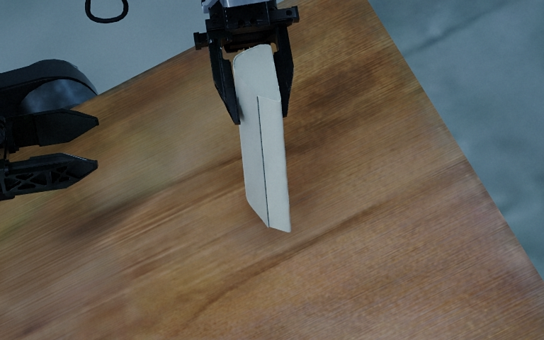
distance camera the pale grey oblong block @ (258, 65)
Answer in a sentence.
Its depth is about 5.6 ft.
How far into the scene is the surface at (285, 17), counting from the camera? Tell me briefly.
Somewhere near 5.7 ft.
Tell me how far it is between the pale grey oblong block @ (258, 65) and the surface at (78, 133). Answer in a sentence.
It comes to 0.5 ft.
